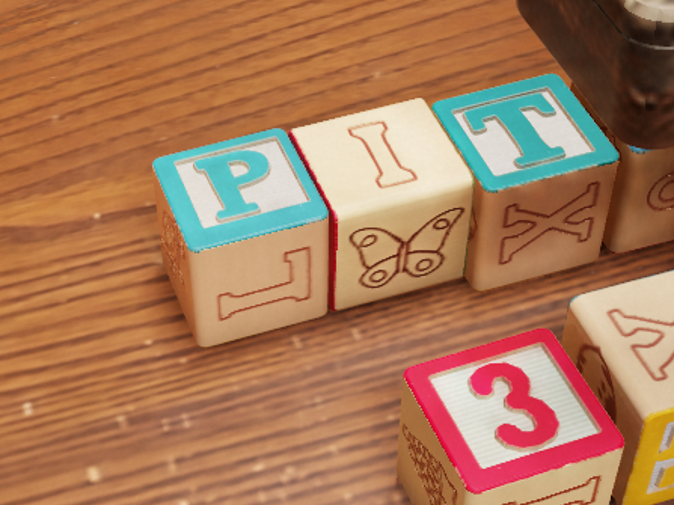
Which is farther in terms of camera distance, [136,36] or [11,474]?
[136,36]

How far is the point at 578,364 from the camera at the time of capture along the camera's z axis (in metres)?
0.28

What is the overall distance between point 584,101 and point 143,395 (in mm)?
114

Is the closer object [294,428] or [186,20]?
[294,428]

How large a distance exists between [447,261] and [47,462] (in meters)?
0.10

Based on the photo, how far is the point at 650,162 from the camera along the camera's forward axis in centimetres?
30.7

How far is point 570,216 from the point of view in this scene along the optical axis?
1.016 ft

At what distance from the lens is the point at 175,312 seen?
1.025 ft

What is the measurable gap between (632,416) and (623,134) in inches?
3.07

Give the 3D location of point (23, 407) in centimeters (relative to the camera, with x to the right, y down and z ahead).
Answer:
(-6.5, 3.2, 29.3)

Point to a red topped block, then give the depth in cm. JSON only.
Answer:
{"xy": [496, 459], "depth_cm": 24.9}

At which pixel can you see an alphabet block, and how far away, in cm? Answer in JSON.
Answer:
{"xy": [242, 214], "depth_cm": 29.0}

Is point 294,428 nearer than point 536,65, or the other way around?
point 294,428

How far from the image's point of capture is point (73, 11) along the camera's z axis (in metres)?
0.39

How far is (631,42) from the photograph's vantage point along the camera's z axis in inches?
7.42

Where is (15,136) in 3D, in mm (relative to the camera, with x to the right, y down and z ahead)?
(-80, -29, 354)

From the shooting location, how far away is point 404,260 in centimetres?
30.7

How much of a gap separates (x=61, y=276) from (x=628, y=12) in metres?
0.17

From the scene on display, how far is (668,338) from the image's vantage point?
0.27 m
